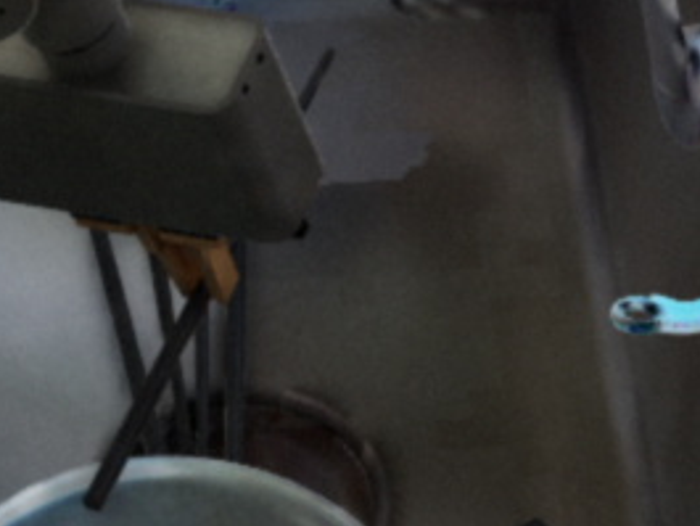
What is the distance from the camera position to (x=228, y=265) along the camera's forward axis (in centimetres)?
250.4

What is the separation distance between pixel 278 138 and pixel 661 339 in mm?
262

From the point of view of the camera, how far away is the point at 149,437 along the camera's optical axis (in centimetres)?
260.3

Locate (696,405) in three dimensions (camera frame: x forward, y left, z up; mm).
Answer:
(2530, -140, -58)

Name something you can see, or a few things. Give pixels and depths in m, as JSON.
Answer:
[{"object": "black chopstick", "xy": [141, 408], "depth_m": 2.477}]

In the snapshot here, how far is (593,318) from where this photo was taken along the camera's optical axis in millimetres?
2668

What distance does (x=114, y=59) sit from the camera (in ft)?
7.826

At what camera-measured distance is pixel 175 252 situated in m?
2.494

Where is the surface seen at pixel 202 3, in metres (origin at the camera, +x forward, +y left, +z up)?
(2.761, 0.065, 0.115)

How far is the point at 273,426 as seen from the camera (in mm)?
2628

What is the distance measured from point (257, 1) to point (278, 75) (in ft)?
1.242

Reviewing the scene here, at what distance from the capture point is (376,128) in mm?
2728

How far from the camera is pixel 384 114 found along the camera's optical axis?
2.733 meters
